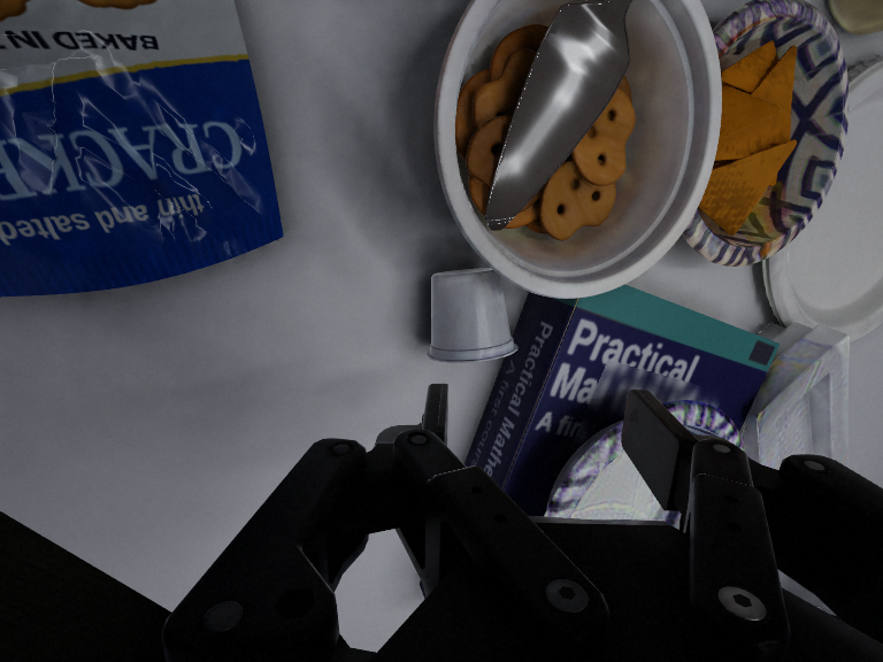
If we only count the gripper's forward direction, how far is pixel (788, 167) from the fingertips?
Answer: 200 millimetres
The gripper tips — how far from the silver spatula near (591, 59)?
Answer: 168 millimetres
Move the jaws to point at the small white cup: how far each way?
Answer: Left 26 millimetres, then up 2 millimetres
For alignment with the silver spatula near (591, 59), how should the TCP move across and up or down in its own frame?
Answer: Right 35 millimetres, then up 132 millimetres
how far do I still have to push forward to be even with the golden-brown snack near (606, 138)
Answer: 118 millimetres
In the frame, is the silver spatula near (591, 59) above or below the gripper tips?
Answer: Above
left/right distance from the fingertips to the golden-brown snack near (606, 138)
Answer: Right 52 millimetres
